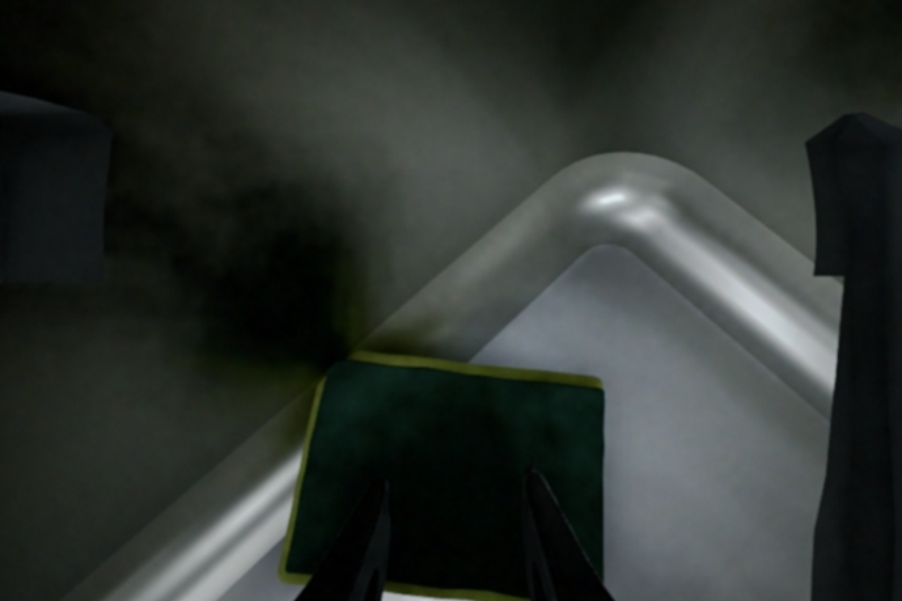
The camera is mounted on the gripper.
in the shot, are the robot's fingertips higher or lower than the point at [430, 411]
Lower.
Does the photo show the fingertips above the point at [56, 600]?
Yes.
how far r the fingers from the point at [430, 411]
Approximately 26 mm.
